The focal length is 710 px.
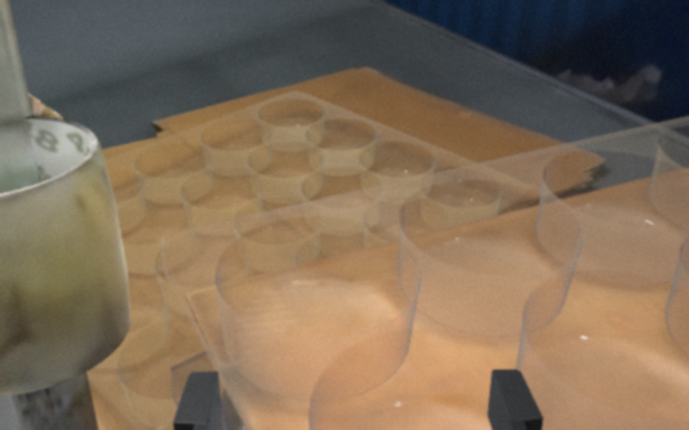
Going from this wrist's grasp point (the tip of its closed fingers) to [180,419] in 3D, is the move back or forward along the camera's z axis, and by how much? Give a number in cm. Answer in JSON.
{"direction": "back", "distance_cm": 2.1}

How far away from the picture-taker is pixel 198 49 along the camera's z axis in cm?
157.3

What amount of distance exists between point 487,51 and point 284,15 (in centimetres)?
55.1

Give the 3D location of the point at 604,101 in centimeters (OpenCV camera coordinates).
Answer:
(49.7, -21.7, 135.0)

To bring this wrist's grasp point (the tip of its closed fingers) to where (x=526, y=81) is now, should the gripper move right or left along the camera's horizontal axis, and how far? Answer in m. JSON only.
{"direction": "right", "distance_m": 0.371}

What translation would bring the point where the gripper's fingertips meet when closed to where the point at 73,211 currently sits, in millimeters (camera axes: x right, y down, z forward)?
(-110, -49, 96)

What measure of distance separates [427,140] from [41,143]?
2.739ft

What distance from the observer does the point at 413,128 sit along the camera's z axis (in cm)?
114.8

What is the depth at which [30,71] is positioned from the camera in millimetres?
1420

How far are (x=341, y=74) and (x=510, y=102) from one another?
1.074 ft

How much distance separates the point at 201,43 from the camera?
5.271 ft

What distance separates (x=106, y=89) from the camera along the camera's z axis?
4.430 ft

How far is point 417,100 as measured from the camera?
1.243 m

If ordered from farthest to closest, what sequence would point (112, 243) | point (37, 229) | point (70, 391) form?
point (70, 391), point (112, 243), point (37, 229)

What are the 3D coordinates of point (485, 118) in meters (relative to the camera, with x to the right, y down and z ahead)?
(0.239, -0.163, 1.200)

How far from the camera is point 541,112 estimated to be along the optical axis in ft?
4.300

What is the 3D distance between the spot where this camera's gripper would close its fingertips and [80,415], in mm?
284

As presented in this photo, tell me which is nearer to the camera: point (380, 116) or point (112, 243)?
point (112, 243)

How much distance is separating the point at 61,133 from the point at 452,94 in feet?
3.691

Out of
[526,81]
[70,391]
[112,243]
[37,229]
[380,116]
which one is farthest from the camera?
[526,81]

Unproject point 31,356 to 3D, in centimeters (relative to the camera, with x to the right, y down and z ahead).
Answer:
(-13.0, 5.9, 29.3)

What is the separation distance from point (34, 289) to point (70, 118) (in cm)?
103.0

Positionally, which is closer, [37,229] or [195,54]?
[37,229]

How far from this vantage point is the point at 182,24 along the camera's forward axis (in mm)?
1730

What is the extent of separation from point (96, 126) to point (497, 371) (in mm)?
1134

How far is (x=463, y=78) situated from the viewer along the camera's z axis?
145.5 cm

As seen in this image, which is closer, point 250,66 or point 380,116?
point 380,116
